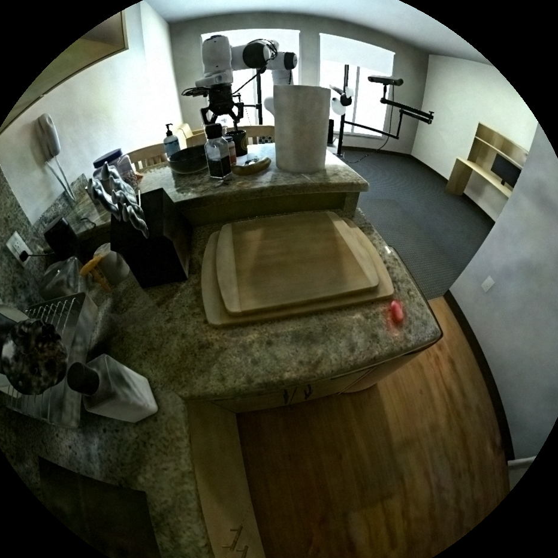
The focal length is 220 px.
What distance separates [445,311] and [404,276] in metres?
1.405

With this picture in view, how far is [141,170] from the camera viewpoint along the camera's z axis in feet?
2.557

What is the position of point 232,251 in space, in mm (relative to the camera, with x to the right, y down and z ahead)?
(-112, -67, 511)

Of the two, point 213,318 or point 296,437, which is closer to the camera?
point 213,318

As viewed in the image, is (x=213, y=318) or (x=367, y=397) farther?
(x=367, y=397)

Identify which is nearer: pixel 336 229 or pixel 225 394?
pixel 225 394

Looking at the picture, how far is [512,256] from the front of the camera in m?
0.798

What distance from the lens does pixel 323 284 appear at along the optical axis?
0.446m

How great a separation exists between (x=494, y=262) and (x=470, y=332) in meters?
0.588

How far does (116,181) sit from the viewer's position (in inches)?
10.25

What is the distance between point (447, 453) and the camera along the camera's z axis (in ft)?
2.413

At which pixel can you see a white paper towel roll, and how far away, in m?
(295, 123), 0.499 m

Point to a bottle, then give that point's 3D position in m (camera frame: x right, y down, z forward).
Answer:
[124,396], at (-0.219, 0.165, 0.220)

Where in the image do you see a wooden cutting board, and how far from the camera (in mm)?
(279,280), 452 mm

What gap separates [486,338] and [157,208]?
77.96 inches

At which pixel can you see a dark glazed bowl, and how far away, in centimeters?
(183, 157), 71.5 centimeters

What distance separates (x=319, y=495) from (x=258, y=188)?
1.393m

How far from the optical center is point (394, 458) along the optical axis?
79.6 centimetres

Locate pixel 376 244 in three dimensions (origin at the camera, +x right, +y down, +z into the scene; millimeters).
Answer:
(283, -102, 581)

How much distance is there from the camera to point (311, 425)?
0.971 m

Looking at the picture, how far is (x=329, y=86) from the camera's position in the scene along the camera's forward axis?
1.015m
